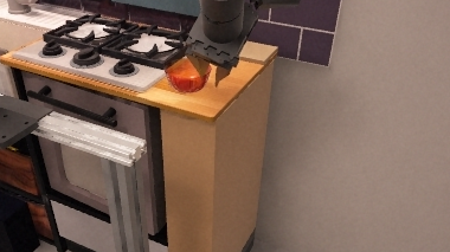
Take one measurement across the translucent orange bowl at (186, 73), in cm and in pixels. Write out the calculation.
Physical span ≈ 7.5 cm
Edges: (163, 68), (207, 82)
Span in pixels = √((207 − 163)² + (82 − 68)²) = 46 px
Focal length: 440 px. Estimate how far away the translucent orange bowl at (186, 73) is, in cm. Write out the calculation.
Distance from the camera = focal length × physical span ÷ span in pixels = 440 × 7.5 ÷ 46 = 71.7 cm
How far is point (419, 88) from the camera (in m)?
0.782
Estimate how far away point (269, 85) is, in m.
0.878
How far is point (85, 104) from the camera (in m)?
0.798
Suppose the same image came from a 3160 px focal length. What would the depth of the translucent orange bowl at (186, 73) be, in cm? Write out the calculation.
Distance from the camera = focal length × physical span ÷ span in pixels = 3160 × 7.5 ÷ 46 = 515.2 cm
